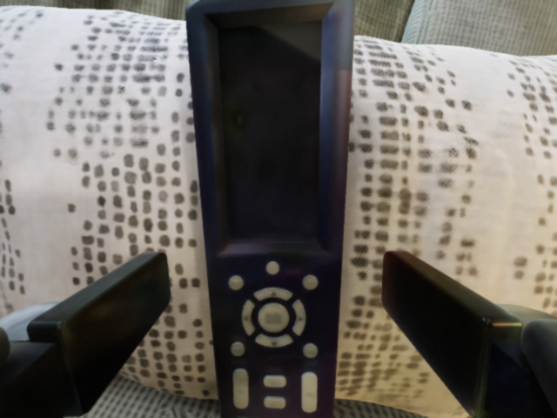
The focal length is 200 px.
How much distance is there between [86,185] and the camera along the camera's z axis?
105 millimetres

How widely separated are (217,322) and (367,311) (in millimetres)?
71

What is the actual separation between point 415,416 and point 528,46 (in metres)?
0.42

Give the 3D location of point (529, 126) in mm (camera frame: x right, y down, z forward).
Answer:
(126, -41, 102)

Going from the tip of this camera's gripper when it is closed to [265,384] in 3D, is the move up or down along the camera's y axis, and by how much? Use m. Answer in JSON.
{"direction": "down", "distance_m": 0.055}

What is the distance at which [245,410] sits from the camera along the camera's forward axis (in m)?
0.09

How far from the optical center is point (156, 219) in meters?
0.10

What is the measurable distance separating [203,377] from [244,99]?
0.15m

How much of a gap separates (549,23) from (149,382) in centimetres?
53.3

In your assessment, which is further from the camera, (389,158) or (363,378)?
(363,378)

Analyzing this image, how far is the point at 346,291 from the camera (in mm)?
98

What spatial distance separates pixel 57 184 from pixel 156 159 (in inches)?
2.19

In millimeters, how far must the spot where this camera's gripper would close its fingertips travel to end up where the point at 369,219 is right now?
48

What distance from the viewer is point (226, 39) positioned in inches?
3.04

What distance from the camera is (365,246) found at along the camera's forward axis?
0.10 metres

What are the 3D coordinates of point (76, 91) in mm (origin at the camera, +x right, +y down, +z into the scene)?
(-106, -62, 107)

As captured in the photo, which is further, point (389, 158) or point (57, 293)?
point (57, 293)

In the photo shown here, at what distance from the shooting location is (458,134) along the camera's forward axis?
0.09m

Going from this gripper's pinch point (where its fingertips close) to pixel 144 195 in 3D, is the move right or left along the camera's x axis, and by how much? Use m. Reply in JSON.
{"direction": "left", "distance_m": 0.066}

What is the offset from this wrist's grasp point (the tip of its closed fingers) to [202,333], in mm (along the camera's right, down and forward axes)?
(-41, 47, 28)

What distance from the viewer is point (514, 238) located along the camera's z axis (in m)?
0.10

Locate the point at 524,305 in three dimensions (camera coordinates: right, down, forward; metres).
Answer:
(0.119, 0.047, 0.099)

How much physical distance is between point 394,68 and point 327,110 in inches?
2.23

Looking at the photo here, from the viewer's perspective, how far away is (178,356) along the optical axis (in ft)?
0.38

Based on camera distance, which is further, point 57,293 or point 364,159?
point 57,293
